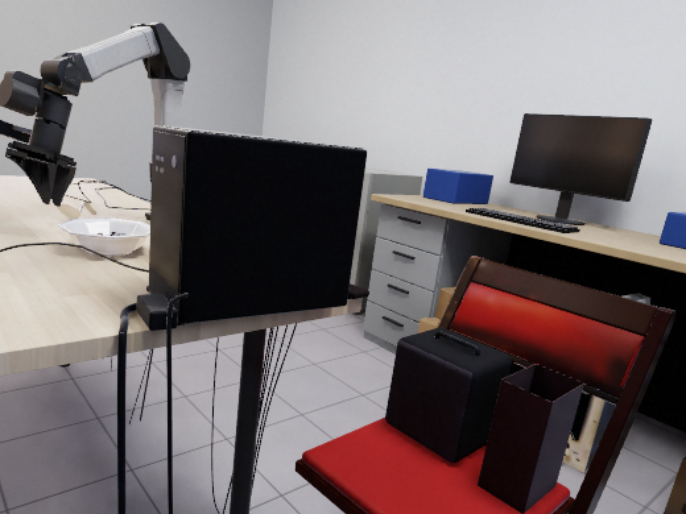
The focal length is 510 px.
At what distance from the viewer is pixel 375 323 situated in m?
2.625

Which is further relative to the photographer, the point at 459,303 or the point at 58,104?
the point at 459,303

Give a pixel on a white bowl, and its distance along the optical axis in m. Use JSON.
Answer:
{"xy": [94, 243], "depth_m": 0.902}

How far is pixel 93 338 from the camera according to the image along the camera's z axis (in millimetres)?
588

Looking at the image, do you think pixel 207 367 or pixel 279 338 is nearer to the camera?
pixel 207 367

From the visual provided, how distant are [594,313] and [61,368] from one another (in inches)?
75.22

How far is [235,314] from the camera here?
27.40 inches

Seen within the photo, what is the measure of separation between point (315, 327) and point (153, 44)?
190.6 cm

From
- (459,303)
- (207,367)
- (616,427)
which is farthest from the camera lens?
(207,367)

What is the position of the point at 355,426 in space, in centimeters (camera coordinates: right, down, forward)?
(4.5, 62.6, 185.8)

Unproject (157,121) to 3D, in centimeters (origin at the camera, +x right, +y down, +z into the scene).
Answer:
(-43.7, -31.8, 118.1)

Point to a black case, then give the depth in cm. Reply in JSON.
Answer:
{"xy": [450, 381], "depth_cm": 91.4}

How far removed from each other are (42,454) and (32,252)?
892mm

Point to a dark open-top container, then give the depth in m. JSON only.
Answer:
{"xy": [536, 454], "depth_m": 0.804}

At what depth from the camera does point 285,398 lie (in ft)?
6.505

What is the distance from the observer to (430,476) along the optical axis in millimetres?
889

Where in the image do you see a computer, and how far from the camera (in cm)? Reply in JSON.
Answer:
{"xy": [279, 252], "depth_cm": 71.3}

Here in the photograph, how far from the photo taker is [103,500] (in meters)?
1.320

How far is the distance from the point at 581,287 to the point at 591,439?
951 mm

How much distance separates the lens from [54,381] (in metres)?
1.866

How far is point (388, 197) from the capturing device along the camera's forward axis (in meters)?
2.477
